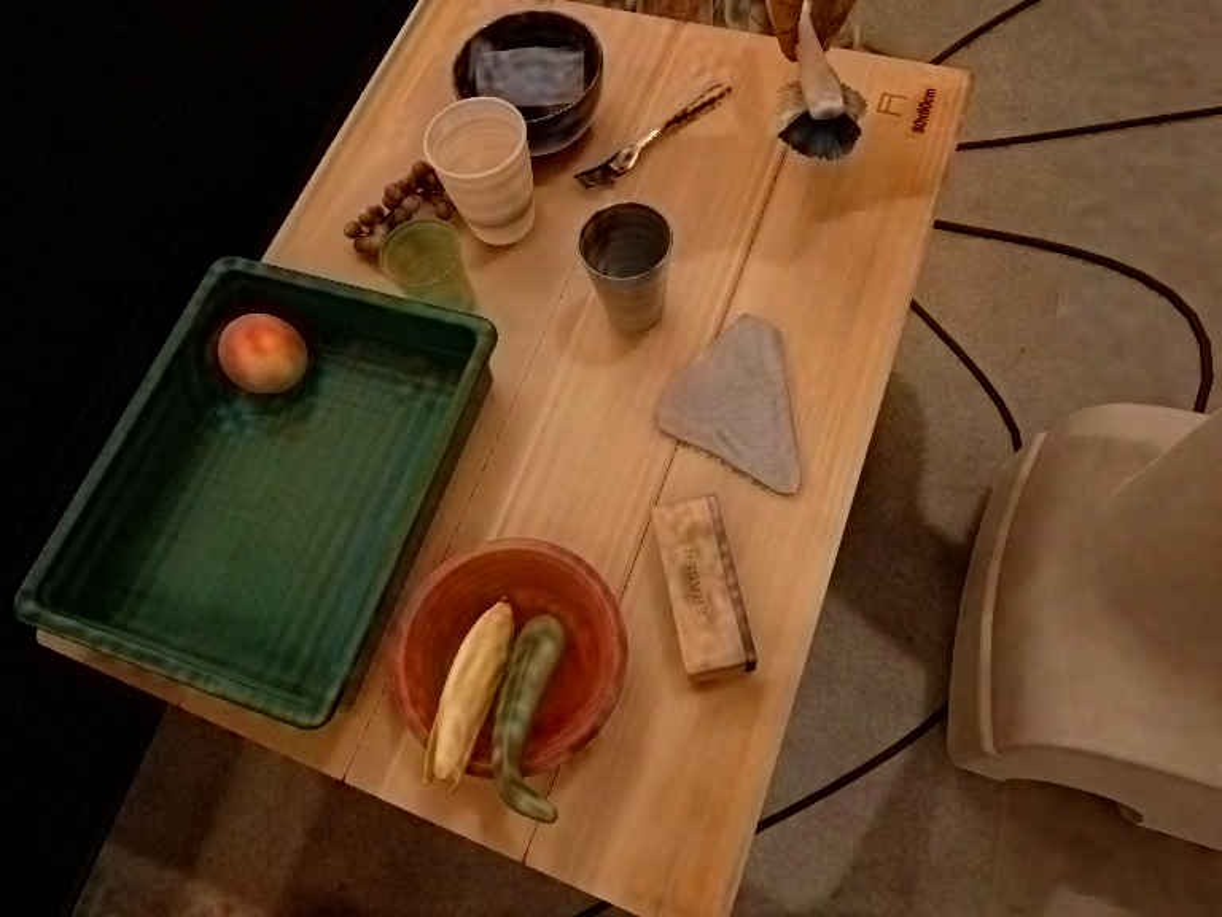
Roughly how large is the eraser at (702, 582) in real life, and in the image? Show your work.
Real size: about 13.1 cm
Endpoints: (685, 500), (723, 676)
Size in the image = sqrt((723 - 685)^2 + (676 - 500)^2) = 180 px
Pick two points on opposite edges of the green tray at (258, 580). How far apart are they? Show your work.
Real size: about 33.1 cm
Endpoints: (172, 679), (343, 283)
Size in the image = sqrt((343 - 172)^2 + (679 - 283)^2) = 431 px
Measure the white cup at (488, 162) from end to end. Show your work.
Real size: about 12.6 cm
Endpoints: (454, 103), (529, 230)
Size in the image = sqrt((529 - 454)^2 + (230 - 103)^2) = 147 px
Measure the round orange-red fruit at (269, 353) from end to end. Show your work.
Real size: about 7.1 cm
Endpoints: (218, 353), (307, 353)
Size in the image = 307 - 218 = 89 px
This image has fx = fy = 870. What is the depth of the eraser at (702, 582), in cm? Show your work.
Distance = focal length * real size / size in the image = 870 * 13.1 / 180 = 63.3 cm
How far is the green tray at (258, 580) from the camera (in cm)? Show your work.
Distance = focal length * real size / size in the image = 870 * 33.1 / 431 = 66.8 cm
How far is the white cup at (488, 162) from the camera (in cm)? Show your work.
Distance = focal length * real size / size in the image = 870 * 12.6 / 147 = 74.6 cm
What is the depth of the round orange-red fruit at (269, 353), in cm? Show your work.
Distance = focal length * real size / size in the image = 870 * 7.1 / 89 = 69.4 cm
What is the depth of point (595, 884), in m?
0.60
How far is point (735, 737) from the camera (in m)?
0.62
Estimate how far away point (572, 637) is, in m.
0.66
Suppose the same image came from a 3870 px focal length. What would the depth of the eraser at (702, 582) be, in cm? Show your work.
Distance = focal length * real size / size in the image = 3870 * 13.1 / 180 = 281.6 cm
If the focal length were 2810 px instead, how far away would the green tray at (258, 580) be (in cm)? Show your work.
Distance = focal length * real size / size in the image = 2810 * 33.1 / 431 = 215.8 cm
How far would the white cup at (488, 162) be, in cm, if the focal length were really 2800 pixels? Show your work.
Distance = focal length * real size / size in the image = 2800 * 12.6 / 147 = 240.0 cm
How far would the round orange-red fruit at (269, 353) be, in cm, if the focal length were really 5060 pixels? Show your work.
Distance = focal length * real size / size in the image = 5060 * 7.1 / 89 = 403.7 cm
